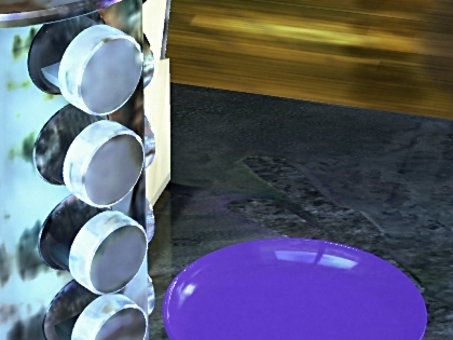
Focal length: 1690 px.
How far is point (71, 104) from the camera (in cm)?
93.0
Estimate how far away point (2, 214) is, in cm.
93.1
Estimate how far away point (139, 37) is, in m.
0.96
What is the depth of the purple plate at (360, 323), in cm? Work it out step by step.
True size ≈ 18.7 cm
Opposite edges: (162, 319), (427, 319)
Apparent size = 427 - 162 = 265 px
Distance from the camera = focal length · true size / apparent size = 1690 · 18.7 / 265 = 119.3 cm
